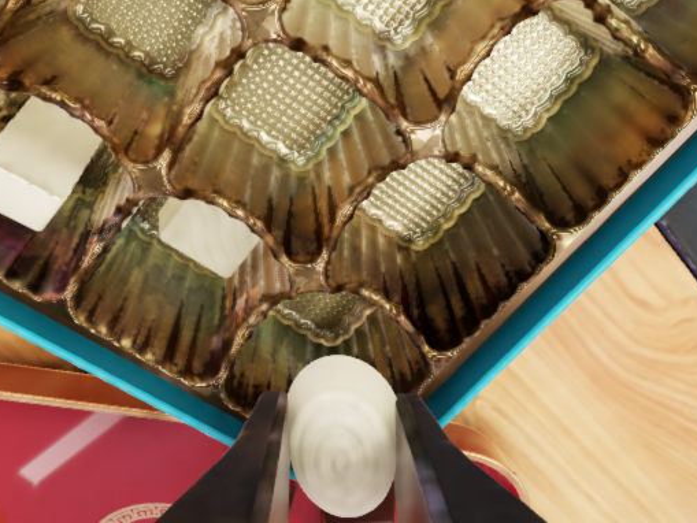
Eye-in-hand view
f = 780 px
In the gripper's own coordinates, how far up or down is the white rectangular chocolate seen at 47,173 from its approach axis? The up/down offset of the white rectangular chocolate seen at 47,173 from the tool axis, in the gripper frame, is 63 millimeters up.
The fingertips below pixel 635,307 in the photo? Yes.
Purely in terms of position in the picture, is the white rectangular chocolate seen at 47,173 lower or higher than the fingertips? The white rectangular chocolate seen at 47,173 is higher in the picture.
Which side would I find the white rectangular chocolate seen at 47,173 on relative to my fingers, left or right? It's left for the white rectangular chocolate seen at 47,173.
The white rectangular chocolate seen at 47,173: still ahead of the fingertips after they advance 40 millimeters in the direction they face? No.
